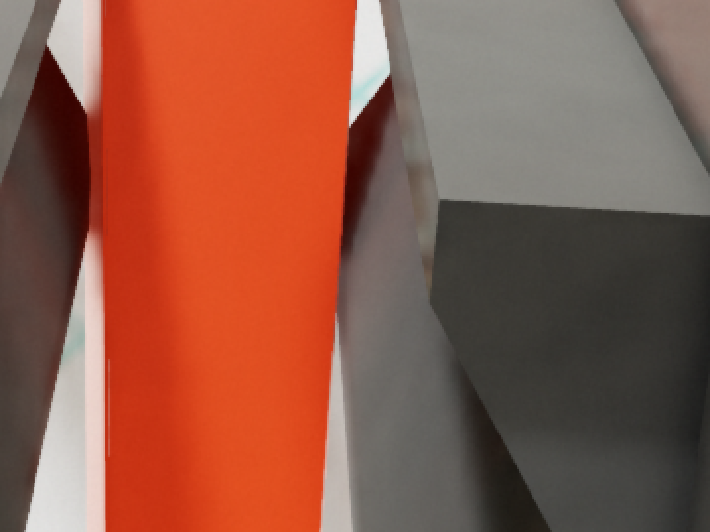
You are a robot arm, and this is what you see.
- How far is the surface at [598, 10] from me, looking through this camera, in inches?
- The estimated depth of the surface at [598, 10] from the camera is 3.0 inches.
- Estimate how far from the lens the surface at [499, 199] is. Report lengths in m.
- The surface at [499, 199] appears at a camera distance of 0.058 metres.
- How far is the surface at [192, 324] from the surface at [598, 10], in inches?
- distance from the surface at [192, 324] to the surface at [598, 10] is roughly 1.2 inches
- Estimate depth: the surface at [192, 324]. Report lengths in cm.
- The camera sees the surface at [192, 324] at a depth of 9.9 centimetres.
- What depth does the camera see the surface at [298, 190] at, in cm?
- From the viewpoint of this photo, the surface at [298, 190] is 10.1 centimetres away.
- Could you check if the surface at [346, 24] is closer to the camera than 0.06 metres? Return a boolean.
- False
